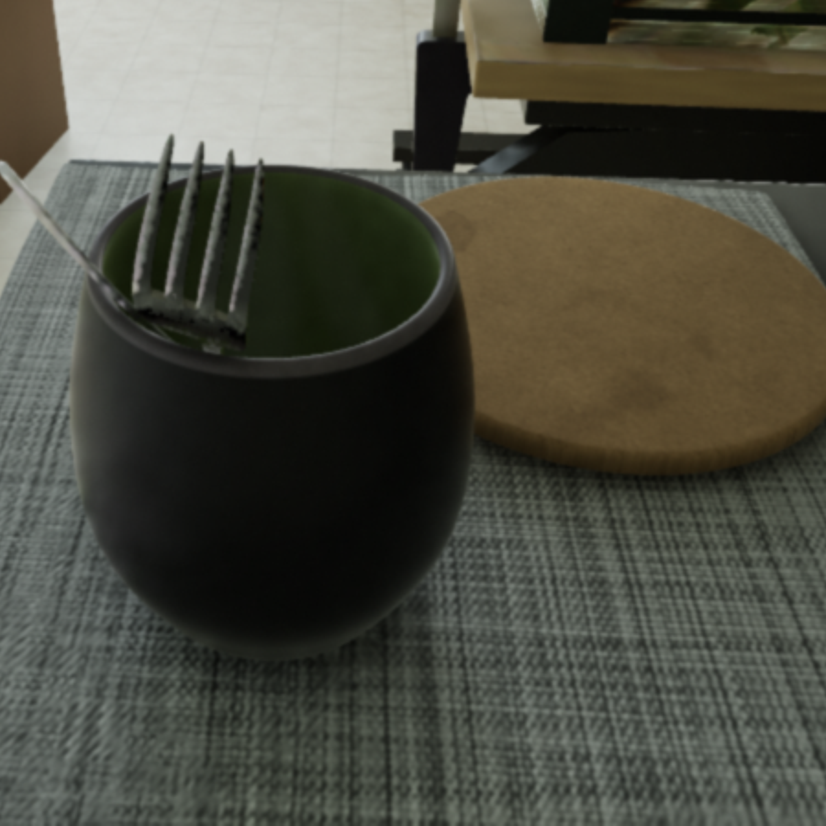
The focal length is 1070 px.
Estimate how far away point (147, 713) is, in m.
0.28
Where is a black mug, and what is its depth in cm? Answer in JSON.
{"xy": [296, 491], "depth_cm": 23.1}
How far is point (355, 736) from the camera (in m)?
0.27
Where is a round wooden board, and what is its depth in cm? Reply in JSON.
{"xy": [670, 362], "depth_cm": 37.9}
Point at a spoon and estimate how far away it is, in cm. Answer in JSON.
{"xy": [76, 256], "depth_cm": 21.3}
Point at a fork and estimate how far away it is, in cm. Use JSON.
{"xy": [167, 301], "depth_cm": 20.5}
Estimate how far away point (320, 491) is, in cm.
23.2
